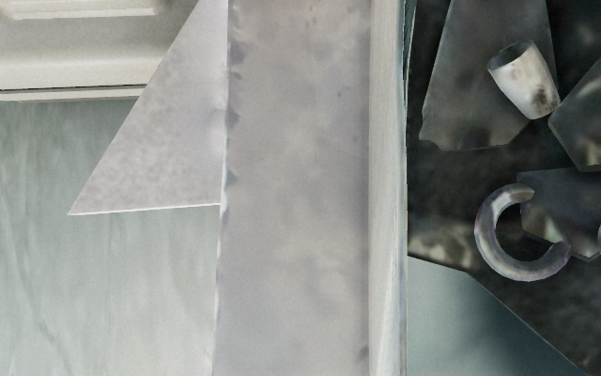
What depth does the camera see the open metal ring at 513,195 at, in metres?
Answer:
Approximately 0.17 m
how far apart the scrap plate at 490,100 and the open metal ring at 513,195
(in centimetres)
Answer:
Approximately 4 cm
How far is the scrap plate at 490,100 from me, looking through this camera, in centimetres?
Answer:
Approximately 18 cm
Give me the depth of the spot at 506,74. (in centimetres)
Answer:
Approximately 17 cm
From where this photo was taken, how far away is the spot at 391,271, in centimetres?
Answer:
Approximately 19 cm
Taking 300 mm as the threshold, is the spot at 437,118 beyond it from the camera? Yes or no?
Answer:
No
